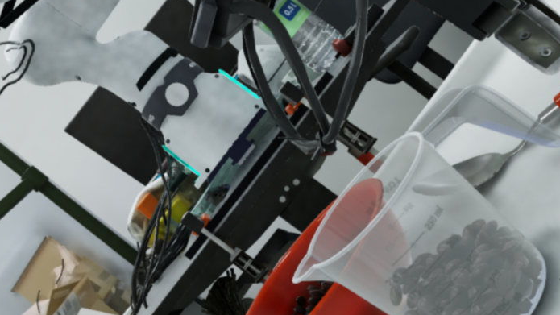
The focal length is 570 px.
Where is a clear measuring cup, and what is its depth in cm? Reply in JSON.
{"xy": [402, 206], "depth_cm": 23.6}
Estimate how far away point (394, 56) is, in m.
1.396
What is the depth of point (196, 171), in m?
0.869
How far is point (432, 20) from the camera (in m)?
1.766
